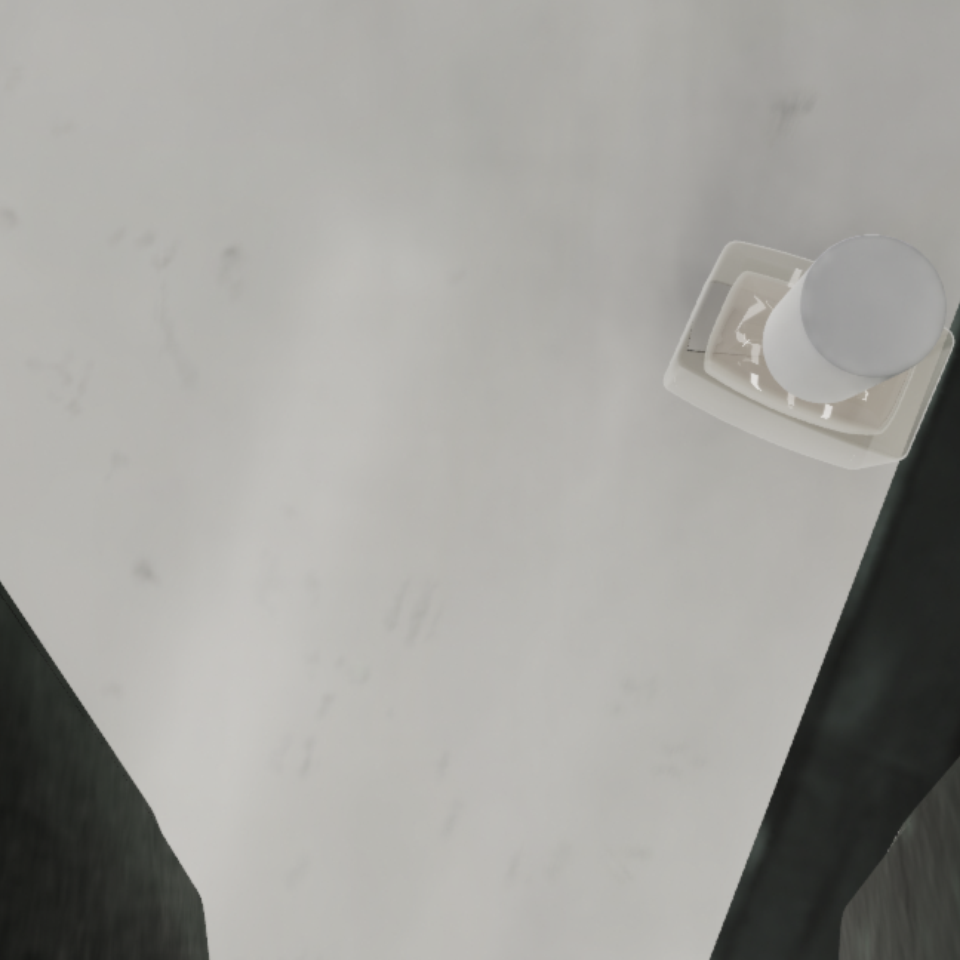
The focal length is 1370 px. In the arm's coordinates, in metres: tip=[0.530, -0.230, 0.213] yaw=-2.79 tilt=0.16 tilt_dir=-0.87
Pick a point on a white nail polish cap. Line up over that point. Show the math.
White nail polish cap: pixel (860, 291)
Where the gripper would land: (556, 618)
Error right in the picture: about 0.034 m
Error up in the picture: about 0.045 m
Picture right, in the arm's axes = (cos(yaw), sin(yaw)) = (cos(-2.79), sin(-2.79)) = (-0.939, -0.344)
Picture up, in the arm's axes = (-sin(yaw), cos(yaw)) = (0.344, -0.939)
Move = error right * picture right + error up * picture up = 0.034 * (-0.939, -0.344) + 0.045 * (0.344, -0.939) = (-0.016, -0.054) m
New position = tip + move = (0.530, -0.230) + (-0.016, -0.054) = (0.514, -0.284) m
Length of the move = sqrt((-0.016)^2 + (-0.054)^2) = 0.056 m
Lined up already (within 0.02 m)? 0.056 >= 0.02, so no
